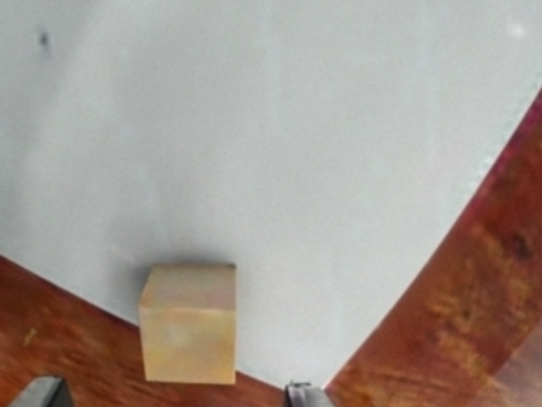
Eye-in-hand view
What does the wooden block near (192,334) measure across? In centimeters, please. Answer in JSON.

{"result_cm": 2.9}

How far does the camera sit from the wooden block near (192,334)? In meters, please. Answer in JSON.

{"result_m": 0.122}

